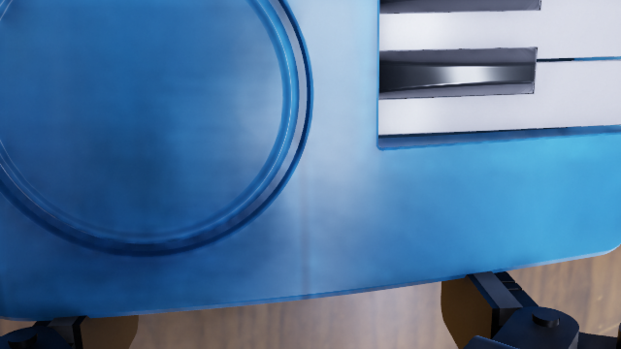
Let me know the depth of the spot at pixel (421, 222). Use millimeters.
123 mm
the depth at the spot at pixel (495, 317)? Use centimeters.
11.3 cm
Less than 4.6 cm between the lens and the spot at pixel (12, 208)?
no
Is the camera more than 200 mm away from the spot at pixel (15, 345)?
no
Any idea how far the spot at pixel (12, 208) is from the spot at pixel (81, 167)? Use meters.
0.016 m
